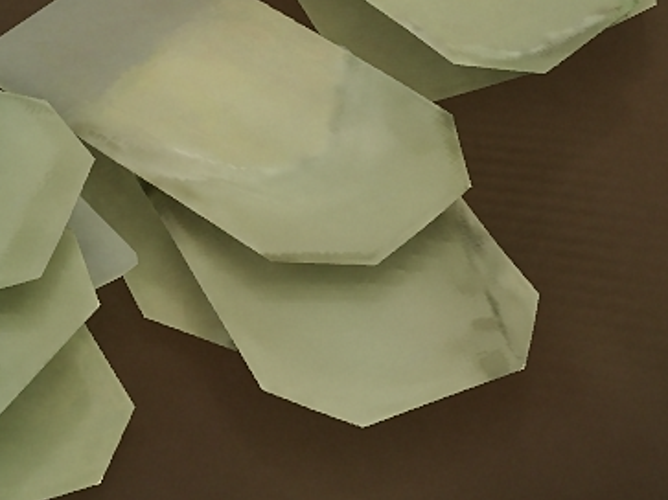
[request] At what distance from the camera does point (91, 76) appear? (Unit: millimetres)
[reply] 354
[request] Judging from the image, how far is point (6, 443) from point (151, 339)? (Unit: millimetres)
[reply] 28
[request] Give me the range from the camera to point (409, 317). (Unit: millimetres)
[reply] 340
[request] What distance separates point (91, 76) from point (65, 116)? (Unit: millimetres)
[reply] 8
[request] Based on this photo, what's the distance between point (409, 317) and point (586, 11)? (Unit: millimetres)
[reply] 59
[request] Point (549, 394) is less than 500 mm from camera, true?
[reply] yes
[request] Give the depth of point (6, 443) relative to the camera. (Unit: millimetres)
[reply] 327
